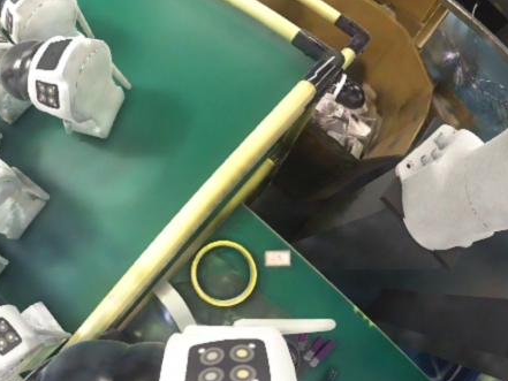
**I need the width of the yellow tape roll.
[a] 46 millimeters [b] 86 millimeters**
b

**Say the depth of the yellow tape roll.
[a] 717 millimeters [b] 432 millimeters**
b

